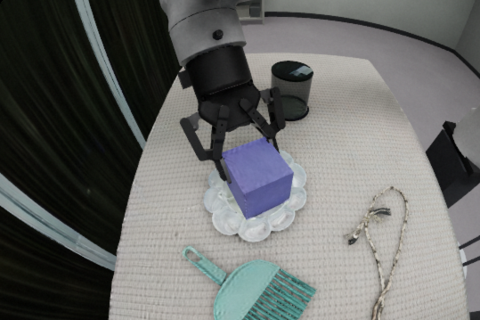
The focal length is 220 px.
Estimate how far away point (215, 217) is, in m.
0.324
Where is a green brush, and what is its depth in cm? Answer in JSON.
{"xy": [235, 301], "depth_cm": 26.9}
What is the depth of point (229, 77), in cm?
22.3
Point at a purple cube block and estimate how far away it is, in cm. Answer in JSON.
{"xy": [247, 163], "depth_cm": 27.9}
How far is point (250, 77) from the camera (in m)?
0.245
